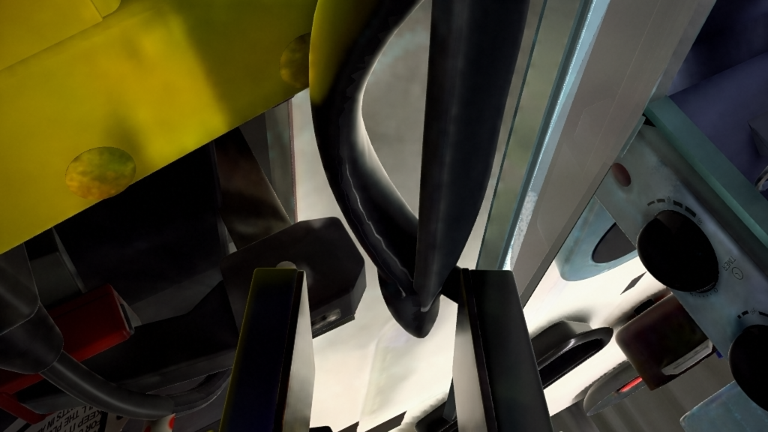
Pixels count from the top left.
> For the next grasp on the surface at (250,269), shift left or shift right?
It's left for the surface at (250,269).
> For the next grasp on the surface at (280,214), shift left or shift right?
It's left for the surface at (280,214).
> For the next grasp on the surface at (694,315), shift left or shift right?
It's right for the surface at (694,315).
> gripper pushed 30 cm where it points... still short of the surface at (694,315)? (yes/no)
No.
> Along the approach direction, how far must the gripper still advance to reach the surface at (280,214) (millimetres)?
Roughly 102 mm.
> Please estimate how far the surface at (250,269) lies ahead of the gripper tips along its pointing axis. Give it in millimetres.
79 mm forward.
